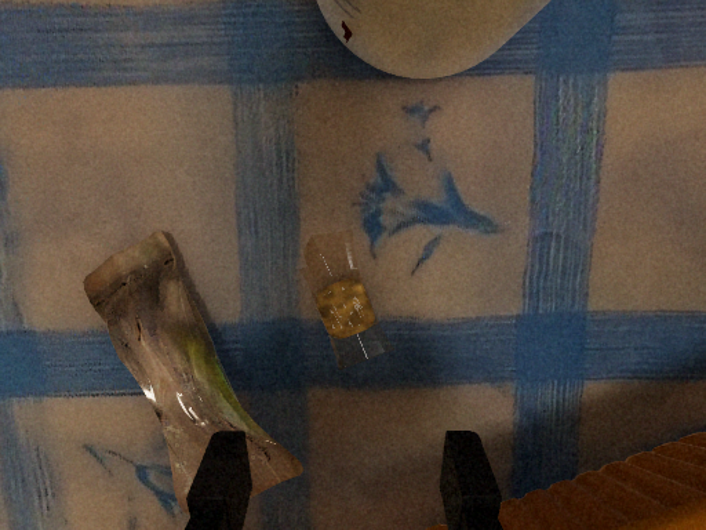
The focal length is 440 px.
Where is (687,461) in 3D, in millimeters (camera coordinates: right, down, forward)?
(125, 74, 166)

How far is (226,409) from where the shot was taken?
0.157 m

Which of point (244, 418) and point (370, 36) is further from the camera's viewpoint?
point (244, 418)

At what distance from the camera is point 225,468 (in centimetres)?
9.1

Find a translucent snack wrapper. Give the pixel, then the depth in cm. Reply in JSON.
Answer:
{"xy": [153, 342], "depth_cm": 15.6}

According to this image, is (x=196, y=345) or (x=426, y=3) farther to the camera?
(x=196, y=345)

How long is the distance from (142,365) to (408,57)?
0.136 m

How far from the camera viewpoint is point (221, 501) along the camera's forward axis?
85 mm

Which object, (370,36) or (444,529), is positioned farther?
(444,529)

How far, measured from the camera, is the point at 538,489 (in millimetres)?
187

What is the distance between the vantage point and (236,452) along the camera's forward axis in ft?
0.310

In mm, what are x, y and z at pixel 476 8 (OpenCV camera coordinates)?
(26, -53, 92)

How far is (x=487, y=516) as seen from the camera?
85 millimetres

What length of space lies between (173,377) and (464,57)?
141 millimetres

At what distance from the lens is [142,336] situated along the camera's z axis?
15.6cm

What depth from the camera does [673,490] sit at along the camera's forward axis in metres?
0.150

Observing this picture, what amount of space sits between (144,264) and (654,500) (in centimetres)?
20.0

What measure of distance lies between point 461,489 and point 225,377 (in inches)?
4.28
